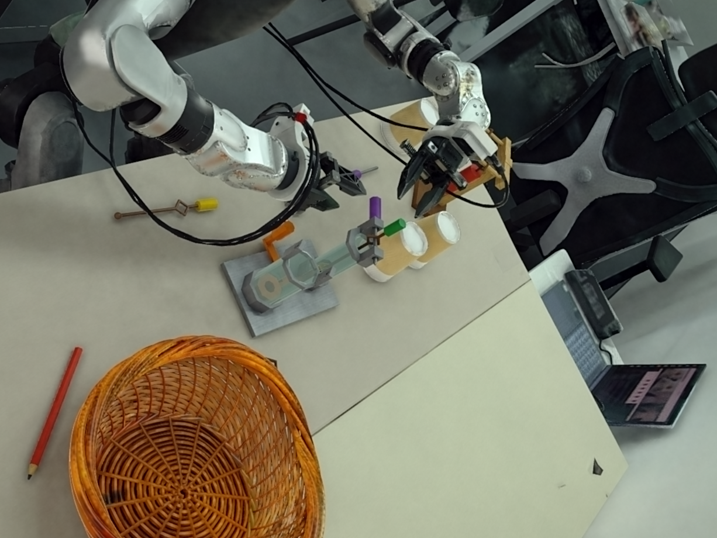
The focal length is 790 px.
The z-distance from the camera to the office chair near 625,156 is 86.4 inches.
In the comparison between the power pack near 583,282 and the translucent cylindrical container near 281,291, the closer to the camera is the translucent cylindrical container.
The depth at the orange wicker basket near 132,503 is 30.5 inches.
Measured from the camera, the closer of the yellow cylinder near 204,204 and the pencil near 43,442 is the pencil.
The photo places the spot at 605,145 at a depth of 87.3 inches.
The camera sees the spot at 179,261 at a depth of 37.1 inches.
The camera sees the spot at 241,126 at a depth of 32.3 inches.
